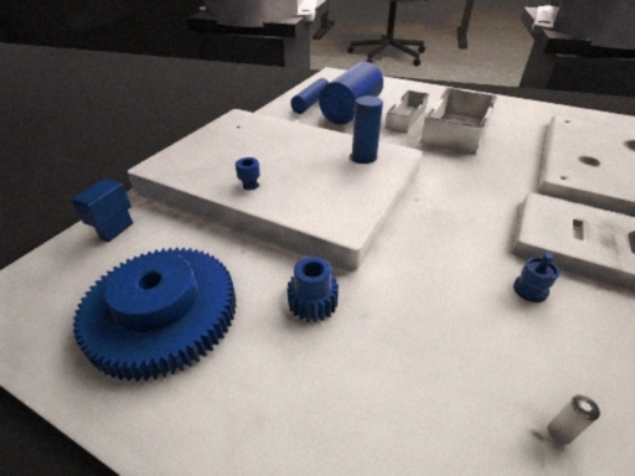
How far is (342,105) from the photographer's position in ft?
0.96

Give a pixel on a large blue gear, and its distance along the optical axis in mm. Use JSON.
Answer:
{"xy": [124, 337], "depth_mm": 141}

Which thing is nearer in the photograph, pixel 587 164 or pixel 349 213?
pixel 349 213

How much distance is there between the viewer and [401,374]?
0.14m

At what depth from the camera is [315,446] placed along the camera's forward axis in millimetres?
122

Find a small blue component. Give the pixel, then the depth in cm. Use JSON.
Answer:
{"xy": [536, 268], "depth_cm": 16.2}

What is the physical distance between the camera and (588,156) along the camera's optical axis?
24.7 cm

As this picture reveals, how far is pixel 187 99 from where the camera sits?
36.1 cm

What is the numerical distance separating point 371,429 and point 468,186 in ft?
0.54

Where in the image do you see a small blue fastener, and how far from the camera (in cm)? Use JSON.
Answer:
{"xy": [247, 170], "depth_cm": 19.9}

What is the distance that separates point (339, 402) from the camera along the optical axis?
13.3cm

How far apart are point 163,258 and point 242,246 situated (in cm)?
4.5

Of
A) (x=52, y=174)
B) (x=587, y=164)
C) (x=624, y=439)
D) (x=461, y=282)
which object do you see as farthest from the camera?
(x=52, y=174)

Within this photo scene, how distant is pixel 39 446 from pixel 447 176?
0.24 metres

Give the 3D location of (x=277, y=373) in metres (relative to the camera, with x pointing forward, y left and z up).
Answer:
(0.141, 0.015, -0.051)

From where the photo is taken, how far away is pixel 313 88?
325 mm

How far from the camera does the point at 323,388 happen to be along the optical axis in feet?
0.45

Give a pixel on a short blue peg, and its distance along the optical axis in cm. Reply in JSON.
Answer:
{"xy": [368, 108], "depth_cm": 20.7}

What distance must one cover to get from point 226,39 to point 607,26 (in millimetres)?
494

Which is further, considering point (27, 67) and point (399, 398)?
point (27, 67)

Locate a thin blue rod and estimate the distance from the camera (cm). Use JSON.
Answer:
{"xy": [306, 97], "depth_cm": 31.4}

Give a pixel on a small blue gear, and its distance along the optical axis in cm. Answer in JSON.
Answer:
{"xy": [314, 280], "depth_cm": 14.8}

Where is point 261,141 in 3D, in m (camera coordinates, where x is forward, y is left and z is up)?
(0.252, 0.038, 0.064)
